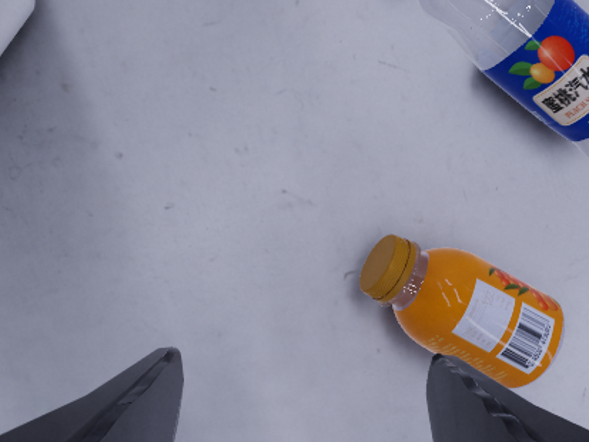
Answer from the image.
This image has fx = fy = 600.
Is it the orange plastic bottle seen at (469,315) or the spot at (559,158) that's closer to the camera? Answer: The orange plastic bottle seen at (469,315).
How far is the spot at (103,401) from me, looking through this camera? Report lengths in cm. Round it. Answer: 10 cm.
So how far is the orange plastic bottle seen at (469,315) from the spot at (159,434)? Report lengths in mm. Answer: 242 mm.
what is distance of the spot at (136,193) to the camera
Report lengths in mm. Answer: 343 mm.
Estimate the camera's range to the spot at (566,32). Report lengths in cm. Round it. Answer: 34 cm.
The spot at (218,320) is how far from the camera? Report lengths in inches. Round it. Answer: 14 in.
